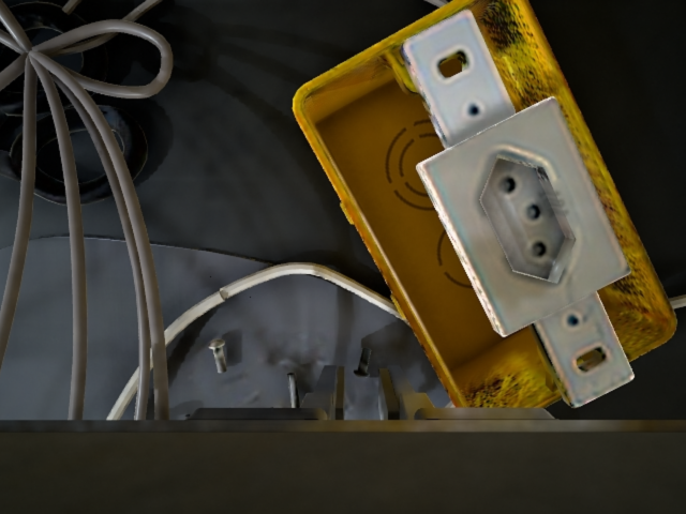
(1) How far back from the lens is the surface at <383, 172>? No need to be exact. Don't use digits.
Solution: seventeen centimetres
(2) From the grey wire coil @ <64, 77>, how far is the white socket @ <531, 176>? No need to be exact. Don't use digits.
Solution: thirteen centimetres
(3) Report the depth value at the surface at <21, 298>. No need to be exact. Don't use digits.
Solution: eighteen centimetres
(4) If I'm looking through this camera, how far away is the grey wire coil @ <64, 77>? No need to be exact. Don't use digits.
Solution: fourteen centimetres
(5) Quick one: depth of the surface at <473, 135>? No need to be exact. Don't use digits.
Solution: thirteen centimetres
(6) Depth to the surface at <456, 177>, please. No need to be exact. Don't use digits.
Solution: thirteen centimetres
(7) What distance separates the surface at <463, 90> from the camera? No need to be exact. Don't use digits.
Solution: thirteen centimetres
(8) closer to camera: the white socket @ <531, 176> or the surface at <276, 38>?
Solution: the white socket @ <531, 176>
